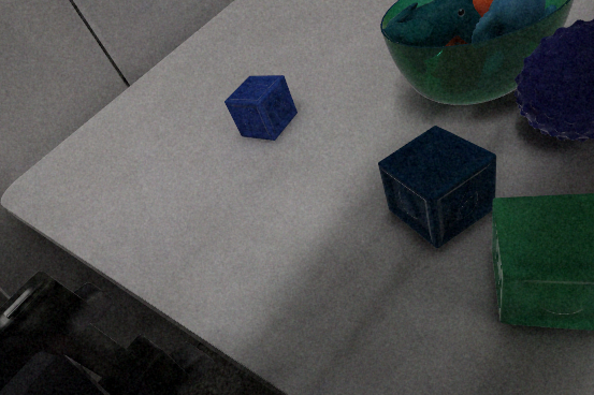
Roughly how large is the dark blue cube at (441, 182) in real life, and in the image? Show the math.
Physical span: about 8.3 cm
Opposite edges: (394, 214), (489, 151)
Apparent span = sqrt((489 - 394)^2 + (214 - 151)^2) = 114 px
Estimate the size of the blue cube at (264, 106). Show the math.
Physical span: about 7.5 cm
Opposite edges: (234, 122), (290, 93)
Apparent span = sqrt((290 - 234)^2 + (122 - 93)^2) = 63 px
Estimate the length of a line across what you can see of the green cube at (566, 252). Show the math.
Physical span: about 7.4 cm
Opposite edges: (564, 194), (570, 329)
Apparent span = sqrt((570 - 564)^2 + (329 - 194)^2) = 135 px
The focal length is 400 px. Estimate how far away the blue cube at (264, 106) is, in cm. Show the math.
Distance = focal length * physical span / apparent span = 400 * 7.5 / 63 = 47.6 cm
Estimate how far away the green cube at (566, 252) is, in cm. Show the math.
Distance = focal length * physical span / apparent span = 400 * 7.4 / 135 = 21.9 cm
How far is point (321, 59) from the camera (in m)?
0.558
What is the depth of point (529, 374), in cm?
21.4
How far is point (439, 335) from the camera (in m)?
0.245
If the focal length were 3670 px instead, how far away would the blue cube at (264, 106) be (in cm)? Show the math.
Distance = focal length * physical span / apparent span = 3670 * 7.5 / 63 = 436.9 cm
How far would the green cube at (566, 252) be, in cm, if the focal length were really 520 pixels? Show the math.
Distance = focal length * physical span / apparent span = 520 * 7.4 / 135 = 28.5 cm
